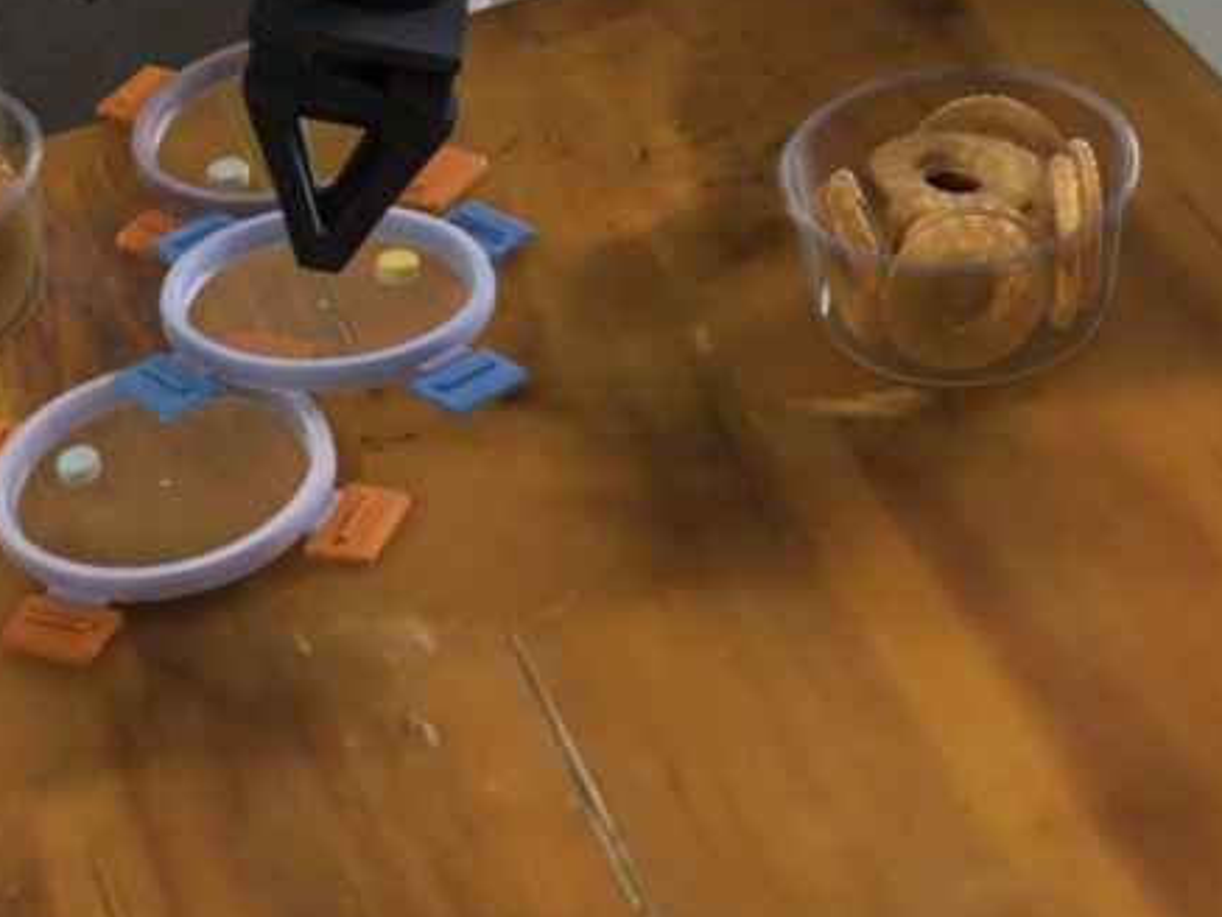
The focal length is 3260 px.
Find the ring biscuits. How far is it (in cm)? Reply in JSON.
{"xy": [1019, 191], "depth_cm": 109.0}
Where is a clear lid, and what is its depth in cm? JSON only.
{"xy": [322, 325], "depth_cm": 114.5}
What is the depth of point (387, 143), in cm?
106.7
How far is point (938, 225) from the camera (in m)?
1.06
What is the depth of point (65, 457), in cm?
112.2
